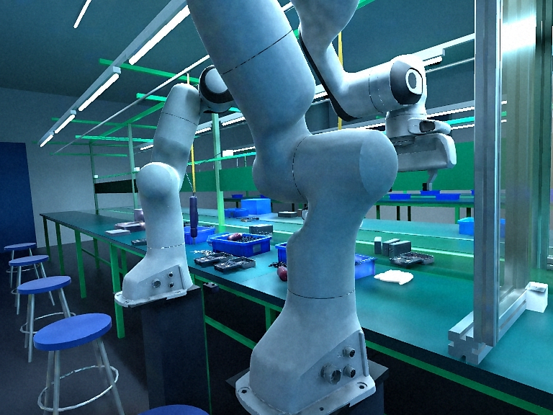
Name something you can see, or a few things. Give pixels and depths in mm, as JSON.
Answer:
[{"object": "black casing", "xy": [405, 261], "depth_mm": 1102}, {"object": "blue ring bin", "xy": [260, 247], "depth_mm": 1409}]

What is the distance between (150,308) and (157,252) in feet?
0.563

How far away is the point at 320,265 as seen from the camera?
0.459m

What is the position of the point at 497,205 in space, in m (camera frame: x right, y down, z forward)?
(0.350, -0.003, 0.493)

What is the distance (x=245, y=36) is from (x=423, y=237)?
1533 millimetres

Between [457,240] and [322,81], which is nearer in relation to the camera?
[322,81]

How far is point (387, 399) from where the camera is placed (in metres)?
1.522

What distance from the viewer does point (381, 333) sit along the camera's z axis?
64.8cm

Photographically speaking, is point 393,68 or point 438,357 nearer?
point 438,357

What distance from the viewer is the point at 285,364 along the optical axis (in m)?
0.428

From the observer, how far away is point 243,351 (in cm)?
202.2

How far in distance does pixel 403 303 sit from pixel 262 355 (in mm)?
481

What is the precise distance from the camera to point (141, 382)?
175.0 centimetres

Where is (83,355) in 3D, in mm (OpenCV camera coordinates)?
(-1274, 979, 2063)

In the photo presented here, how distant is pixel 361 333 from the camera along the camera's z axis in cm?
47.2

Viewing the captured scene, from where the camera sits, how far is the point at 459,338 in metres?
0.541

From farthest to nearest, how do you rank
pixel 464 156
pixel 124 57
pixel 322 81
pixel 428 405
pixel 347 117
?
pixel 124 57, pixel 428 405, pixel 464 156, pixel 347 117, pixel 322 81

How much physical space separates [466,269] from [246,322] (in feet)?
5.842
